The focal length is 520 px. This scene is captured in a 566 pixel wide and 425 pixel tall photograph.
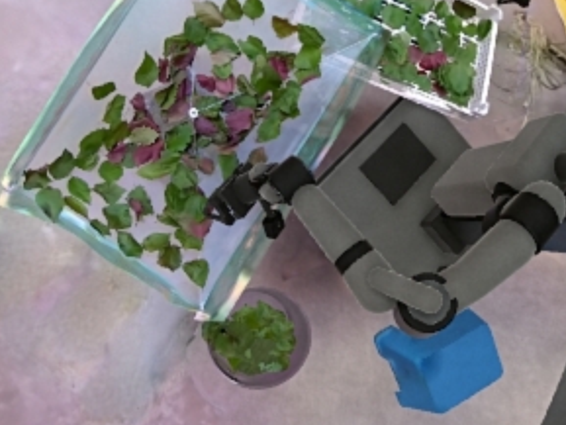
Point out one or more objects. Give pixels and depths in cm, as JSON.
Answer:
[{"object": "leaves", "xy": [253, 341], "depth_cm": 142.3}, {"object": "white plastic crate", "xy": [459, 110], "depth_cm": 145.4}]

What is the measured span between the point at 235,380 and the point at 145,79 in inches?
33.57

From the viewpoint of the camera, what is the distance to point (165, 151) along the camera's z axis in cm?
124.6

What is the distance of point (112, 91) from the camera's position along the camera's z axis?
1.114 meters

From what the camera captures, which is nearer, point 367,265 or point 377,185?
point 367,265

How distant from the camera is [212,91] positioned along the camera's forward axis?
50.15 inches

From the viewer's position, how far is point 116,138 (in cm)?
119.2

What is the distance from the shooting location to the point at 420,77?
1446 millimetres

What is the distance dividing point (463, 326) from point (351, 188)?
0.551 metres

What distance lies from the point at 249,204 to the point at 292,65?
45.3 cm

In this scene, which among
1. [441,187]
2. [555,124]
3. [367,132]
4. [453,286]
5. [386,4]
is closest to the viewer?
[453,286]

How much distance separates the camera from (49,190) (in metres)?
1.045

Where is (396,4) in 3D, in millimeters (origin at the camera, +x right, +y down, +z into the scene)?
(339, -623, 1455)

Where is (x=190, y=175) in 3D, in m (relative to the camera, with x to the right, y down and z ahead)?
(-0.225, -0.091, 1.259)

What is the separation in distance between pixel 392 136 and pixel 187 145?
58.9 centimetres

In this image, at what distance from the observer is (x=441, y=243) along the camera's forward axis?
56.70 inches

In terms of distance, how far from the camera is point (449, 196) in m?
1.155

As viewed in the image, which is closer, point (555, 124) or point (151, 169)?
point (555, 124)
